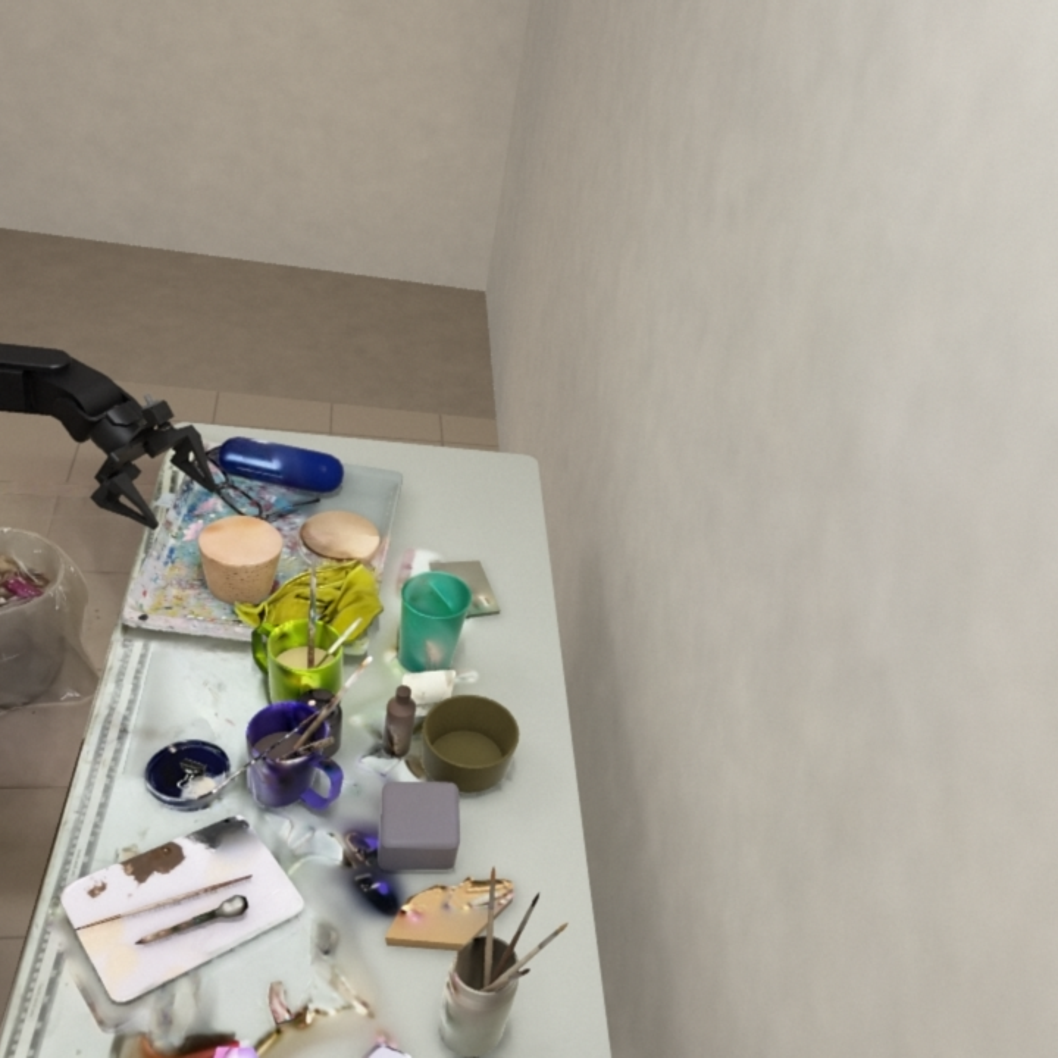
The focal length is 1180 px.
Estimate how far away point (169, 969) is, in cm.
113.3
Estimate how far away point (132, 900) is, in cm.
117.9
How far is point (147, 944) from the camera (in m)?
1.148
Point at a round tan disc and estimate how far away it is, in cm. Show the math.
Position in the image: (334, 538)
Opposite edges: (298, 539), (379, 539)
Span in pixels = 379 - 298 = 81 px
Real span ≈ 10.9 cm
Distance from the camera = focal length × real span / span in pixels = 1180 × 10.9 / 81 = 158.8 cm
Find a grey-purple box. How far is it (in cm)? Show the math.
Position in the image: (431, 839)
Opposite edges: (418, 781), (418, 869)
Span in pixels = 869 - 781 = 88 px
Real span ≈ 9.5 cm
Distance from the camera = focal length × real span / span in pixels = 1180 × 9.5 / 88 = 127.4 cm
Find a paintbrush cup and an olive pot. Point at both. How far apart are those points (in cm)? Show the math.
Paintbrush cup: at (469, 1027), depth ≈ 110.2 cm
Olive pot: at (475, 758), depth ≈ 141.7 cm
Difference across the image ≈ 19.5 cm
Depth difference = 141.7 - 110.2 = 31.5 cm
Distance = √(difference across the image² + depth difference²) = √(19.5² + 31.5²) = 37.0 cm
